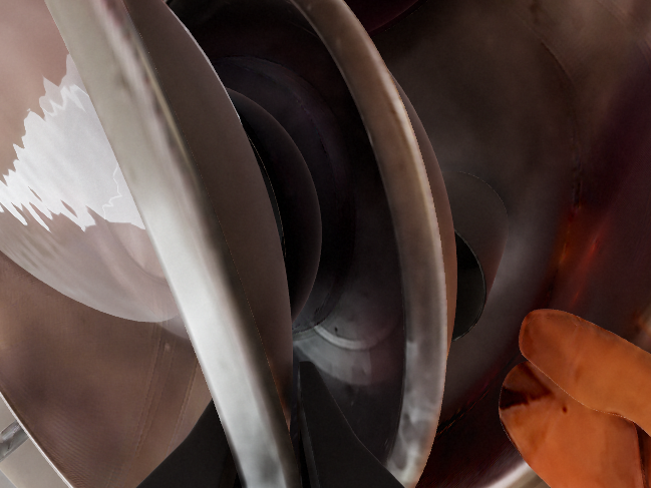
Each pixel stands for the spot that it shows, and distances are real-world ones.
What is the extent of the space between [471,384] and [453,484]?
0.080 metres

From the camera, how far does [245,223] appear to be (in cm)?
7.6

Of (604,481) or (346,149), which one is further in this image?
(346,149)

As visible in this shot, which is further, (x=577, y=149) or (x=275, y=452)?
(x=577, y=149)

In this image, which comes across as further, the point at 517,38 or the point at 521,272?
the point at 521,272

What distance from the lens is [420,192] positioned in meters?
0.097

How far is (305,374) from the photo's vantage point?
0.314 feet

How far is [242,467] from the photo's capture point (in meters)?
0.060

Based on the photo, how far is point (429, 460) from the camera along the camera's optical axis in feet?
0.751

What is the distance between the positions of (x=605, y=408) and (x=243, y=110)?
16.7cm

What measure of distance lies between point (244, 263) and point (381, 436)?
0.145 metres

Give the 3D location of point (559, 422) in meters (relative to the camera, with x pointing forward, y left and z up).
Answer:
(0.131, -0.074, -0.053)

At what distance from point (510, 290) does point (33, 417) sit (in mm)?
287

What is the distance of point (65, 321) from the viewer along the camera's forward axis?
23.6 cm

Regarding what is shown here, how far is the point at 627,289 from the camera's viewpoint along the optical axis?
0.142m

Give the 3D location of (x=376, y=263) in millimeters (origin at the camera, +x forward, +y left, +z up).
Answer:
(211, -22, -8)

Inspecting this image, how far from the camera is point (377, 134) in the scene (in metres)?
0.101
